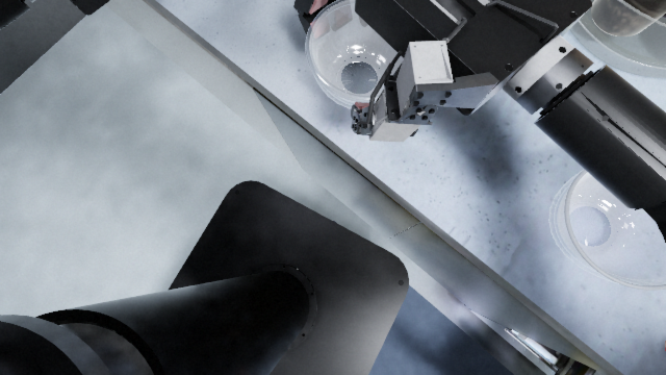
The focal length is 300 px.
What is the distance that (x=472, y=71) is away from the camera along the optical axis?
0.635 feet

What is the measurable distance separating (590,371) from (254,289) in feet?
2.257

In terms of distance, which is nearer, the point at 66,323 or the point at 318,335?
the point at 66,323

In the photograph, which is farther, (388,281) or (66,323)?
(388,281)

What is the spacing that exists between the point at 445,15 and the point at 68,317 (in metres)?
0.335

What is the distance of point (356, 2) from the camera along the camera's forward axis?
242mm

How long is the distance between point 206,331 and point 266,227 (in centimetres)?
52.4

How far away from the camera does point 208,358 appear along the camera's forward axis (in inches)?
9.86

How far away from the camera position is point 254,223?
796 millimetres

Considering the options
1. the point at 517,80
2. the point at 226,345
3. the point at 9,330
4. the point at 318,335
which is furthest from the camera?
the point at 318,335

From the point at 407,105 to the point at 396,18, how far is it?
2.66 inches

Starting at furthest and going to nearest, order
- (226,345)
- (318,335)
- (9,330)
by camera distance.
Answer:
1. (318,335)
2. (226,345)
3. (9,330)

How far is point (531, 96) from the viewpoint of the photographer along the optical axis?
0.207 m

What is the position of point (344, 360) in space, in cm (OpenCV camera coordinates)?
(2.8, 40.5, 70.8)

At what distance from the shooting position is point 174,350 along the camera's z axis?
0.725 feet

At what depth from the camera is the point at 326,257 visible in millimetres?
763

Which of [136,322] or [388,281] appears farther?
[388,281]

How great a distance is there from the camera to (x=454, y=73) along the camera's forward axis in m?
0.207

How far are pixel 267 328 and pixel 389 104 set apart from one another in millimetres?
332

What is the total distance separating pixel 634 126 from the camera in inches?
7.05

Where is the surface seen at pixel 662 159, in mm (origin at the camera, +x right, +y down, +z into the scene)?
(191, -16, 175)

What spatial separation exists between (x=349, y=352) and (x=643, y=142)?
69.1 cm

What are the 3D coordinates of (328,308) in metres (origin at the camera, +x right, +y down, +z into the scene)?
(-0.011, 0.295, 0.736)
